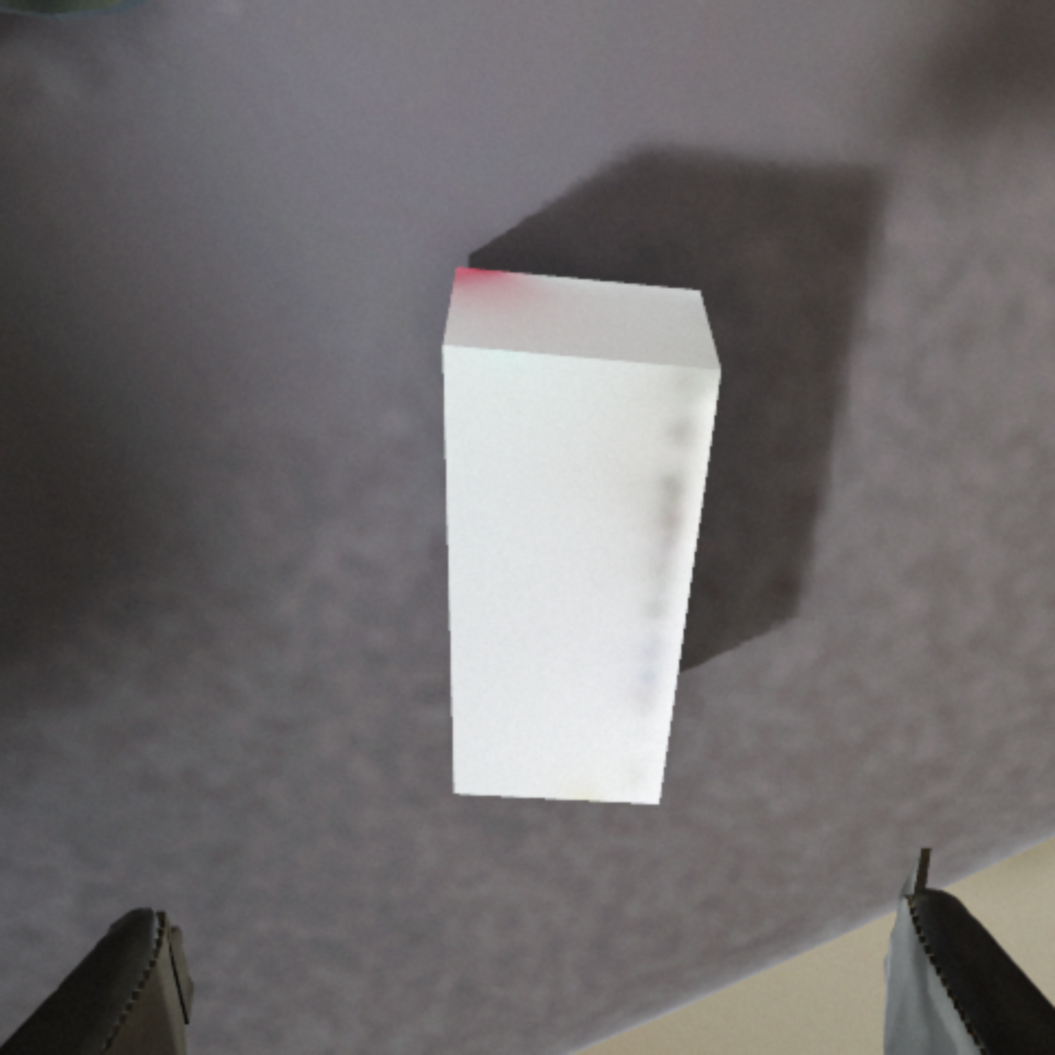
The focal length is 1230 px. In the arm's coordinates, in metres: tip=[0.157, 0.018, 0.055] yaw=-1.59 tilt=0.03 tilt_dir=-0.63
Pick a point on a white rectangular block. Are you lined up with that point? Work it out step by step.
White rectangular block: at (579, 469)
Where the gripper would land: (546, 562)
Gap right in the image ≈ 0.003 m
Gap up in the image ≈ 0.013 m
Image right, in the arm's axes = (cos(yaw), sin(yaw)) = (cos(-1.59), sin(-1.59)) = (-0.019, -1.000)
Image up, in the arm's axes = (-sin(yaw), cos(yaw)) = (1.000, -0.019)
Move = gap right × image right + gap up × image up = 0.003 × (-0.019, -1.000) + 0.013 × (1.000, -0.019) = (0.013, -0.003) m
Goal = tip + move = (0.157, 0.018) + (0.013, -0.003) = (0.170, 0.015) m
Distance to move = √(0.013² + (-0.003)²) = 0.013 m
Lined up (within 0.02 m)? 0.013 < 0.02, so yes
